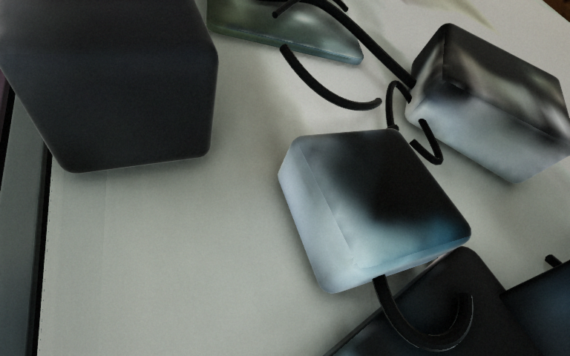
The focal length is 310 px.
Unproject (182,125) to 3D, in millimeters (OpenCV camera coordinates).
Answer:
(-44, -23, 132)

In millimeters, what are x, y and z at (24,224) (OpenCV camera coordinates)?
(-210, 37, 246)

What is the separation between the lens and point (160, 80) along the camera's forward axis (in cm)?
10.9

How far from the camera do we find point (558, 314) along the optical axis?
0.449 feet

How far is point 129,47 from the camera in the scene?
99 millimetres

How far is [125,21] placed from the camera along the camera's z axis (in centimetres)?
10.5

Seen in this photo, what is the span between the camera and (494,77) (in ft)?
0.705

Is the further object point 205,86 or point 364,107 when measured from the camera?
point 364,107

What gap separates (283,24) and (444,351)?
9.44 inches

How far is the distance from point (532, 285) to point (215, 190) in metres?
0.157

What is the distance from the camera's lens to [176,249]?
13.3 centimetres

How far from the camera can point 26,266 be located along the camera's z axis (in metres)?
0.231

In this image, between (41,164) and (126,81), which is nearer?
(126,81)

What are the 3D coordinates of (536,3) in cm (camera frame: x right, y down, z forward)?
(46.0, -32.0, 55.9)

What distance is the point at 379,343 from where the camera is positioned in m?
0.121

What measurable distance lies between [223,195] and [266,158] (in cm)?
3.6

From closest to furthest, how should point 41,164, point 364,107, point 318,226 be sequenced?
point 318,226, point 364,107, point 41,164

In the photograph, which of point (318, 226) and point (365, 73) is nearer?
point (318, 226)

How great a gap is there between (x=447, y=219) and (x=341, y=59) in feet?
0.549

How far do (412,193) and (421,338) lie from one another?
0.059 m

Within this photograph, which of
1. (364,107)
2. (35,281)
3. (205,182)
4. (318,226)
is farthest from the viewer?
(35,281)

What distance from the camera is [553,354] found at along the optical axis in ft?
0.452

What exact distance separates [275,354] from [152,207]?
0.083m
